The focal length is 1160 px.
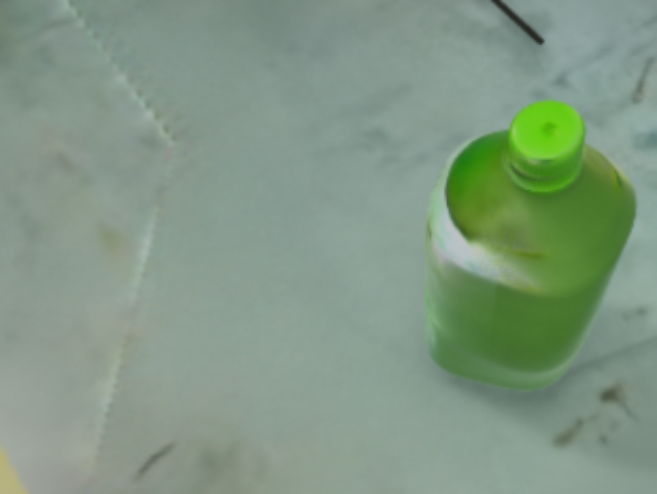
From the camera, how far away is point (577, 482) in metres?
0.612

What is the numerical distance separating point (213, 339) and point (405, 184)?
149 millimetres

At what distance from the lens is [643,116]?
0.711 m

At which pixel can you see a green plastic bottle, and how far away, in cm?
[490, 275], 50.6 cm

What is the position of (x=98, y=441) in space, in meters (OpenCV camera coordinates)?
(-0.128, 0.108, 0.643)

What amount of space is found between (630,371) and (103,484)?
294 mm

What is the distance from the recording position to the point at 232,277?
2.241 feet

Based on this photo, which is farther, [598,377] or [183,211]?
[183,211]

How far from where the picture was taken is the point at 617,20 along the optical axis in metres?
0.745

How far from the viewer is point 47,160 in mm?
731

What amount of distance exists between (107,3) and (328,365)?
1.002 feet

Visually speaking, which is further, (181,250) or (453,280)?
(181,250)

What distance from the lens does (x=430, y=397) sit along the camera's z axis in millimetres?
640

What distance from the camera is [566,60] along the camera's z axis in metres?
0.734

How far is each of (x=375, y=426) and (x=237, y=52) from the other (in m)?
0.270

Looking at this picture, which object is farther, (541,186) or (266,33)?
(266,33)

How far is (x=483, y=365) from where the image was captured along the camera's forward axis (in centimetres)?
58.6

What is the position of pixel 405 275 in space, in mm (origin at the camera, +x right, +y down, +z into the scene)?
(44, 17, 675)
